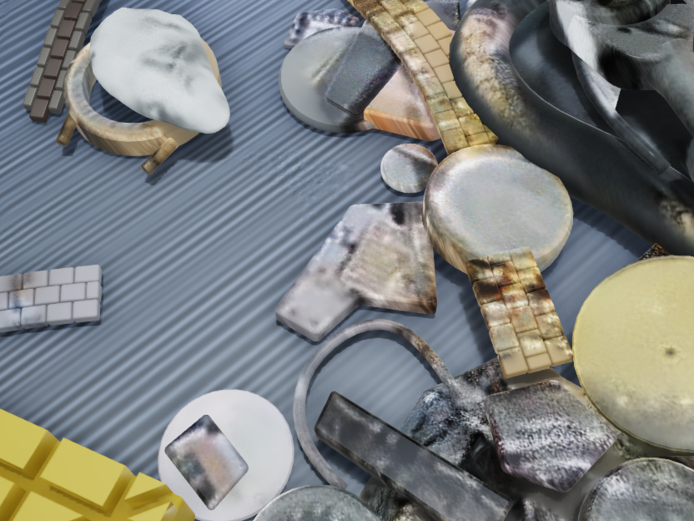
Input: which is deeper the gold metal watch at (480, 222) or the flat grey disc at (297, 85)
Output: the flat grey disc
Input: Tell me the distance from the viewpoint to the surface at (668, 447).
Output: about 153 millimetres
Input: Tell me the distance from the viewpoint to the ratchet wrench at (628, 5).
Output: about 179 millimetres
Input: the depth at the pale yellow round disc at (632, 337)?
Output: about 164 millimetres
